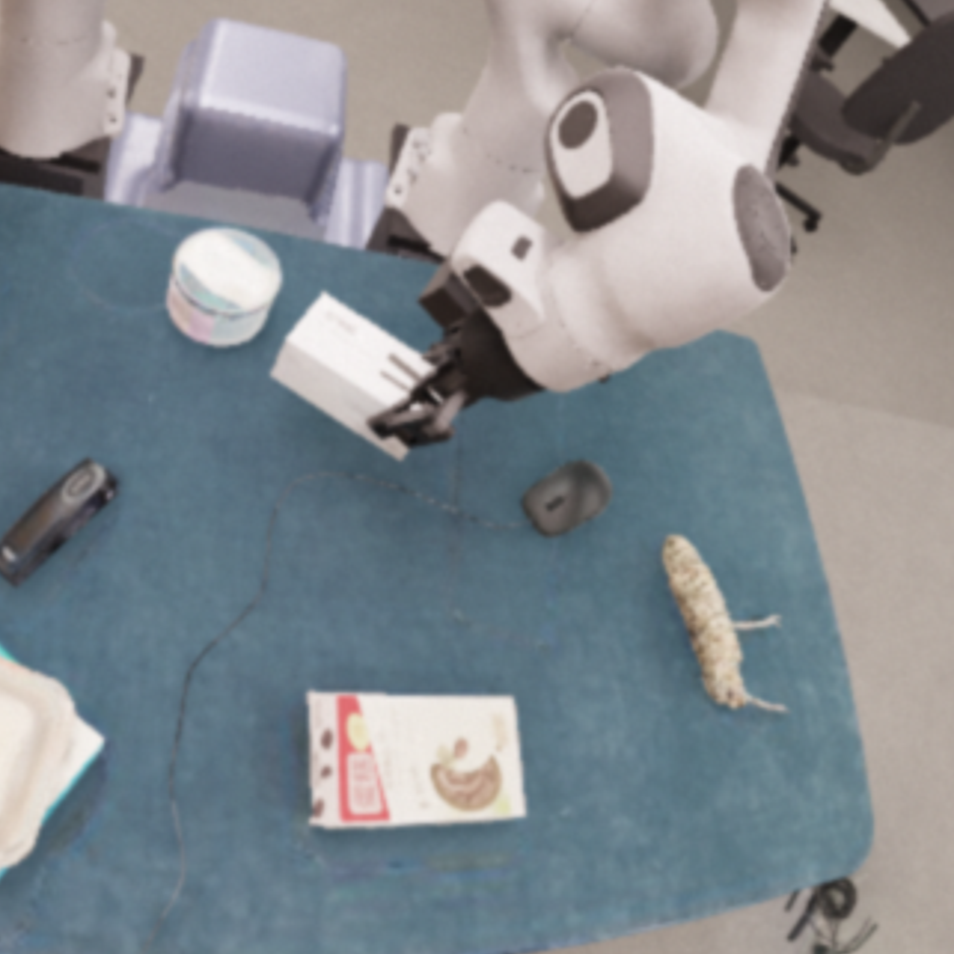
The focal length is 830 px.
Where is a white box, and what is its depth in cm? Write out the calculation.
Location: (337, 349)
Opposite edges: (332, 416), (387, 333)
Span in pixels = √((387 − 332)² + (416 − 333)²) = 100 px
True span ≈ 8.0 cm
Depth = focal length × true span / span in pixels = 830 × 8.0 / 100 = 66.4 cm
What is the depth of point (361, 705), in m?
0.59
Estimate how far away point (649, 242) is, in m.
0.44
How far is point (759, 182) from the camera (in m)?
0.42
